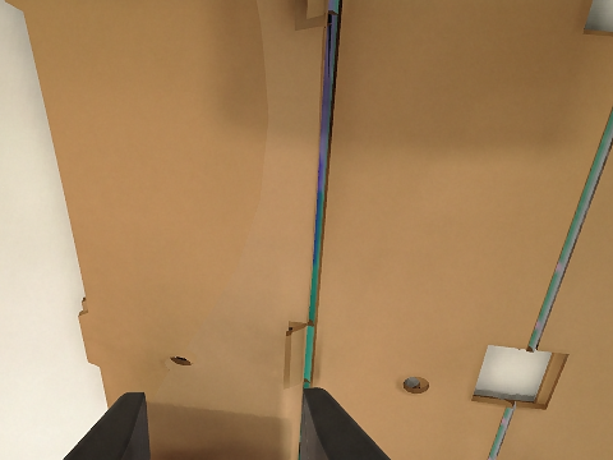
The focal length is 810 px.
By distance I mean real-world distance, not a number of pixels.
What is the distance between the point at (249,78) and the point at (447,247), measured point to point?
9.4 cm.
i need the depth for the point at (600,178)
26.2 cm.
Farther one, the point at (249,78) or the point at (447,247)?
The point at (447,247).
